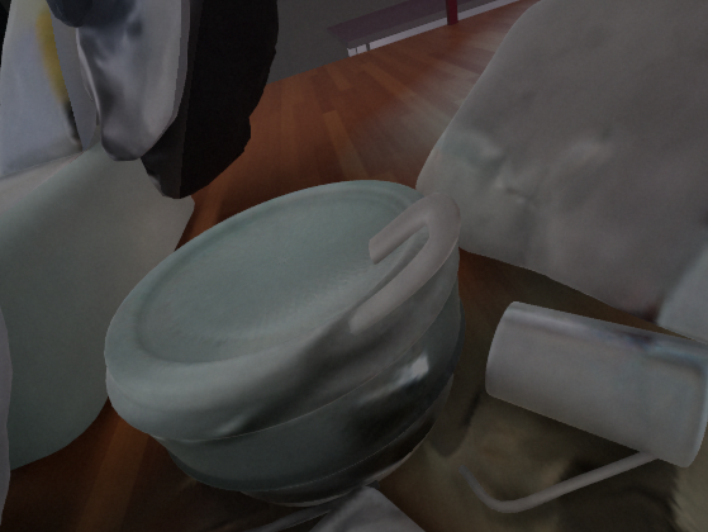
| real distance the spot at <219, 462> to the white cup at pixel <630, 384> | 15 cm. |
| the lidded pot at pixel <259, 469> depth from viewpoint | 13 cm. |
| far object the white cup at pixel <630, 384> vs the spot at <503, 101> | The spot at <503, 101>. |
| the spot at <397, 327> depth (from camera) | 12 cm. |
